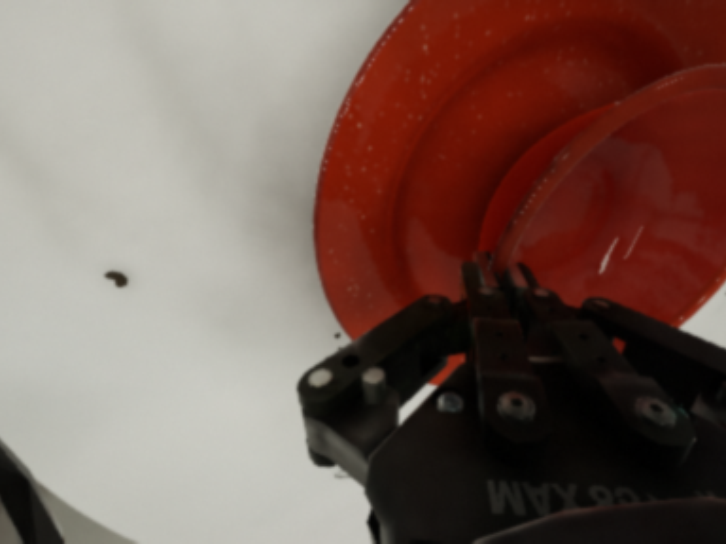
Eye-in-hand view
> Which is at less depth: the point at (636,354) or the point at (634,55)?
point at (636,354)
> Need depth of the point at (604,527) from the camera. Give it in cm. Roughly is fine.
3
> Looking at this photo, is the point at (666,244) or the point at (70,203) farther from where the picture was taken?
point at (666,244)
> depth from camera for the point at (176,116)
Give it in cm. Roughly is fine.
16
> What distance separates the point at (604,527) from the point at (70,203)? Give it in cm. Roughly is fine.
21
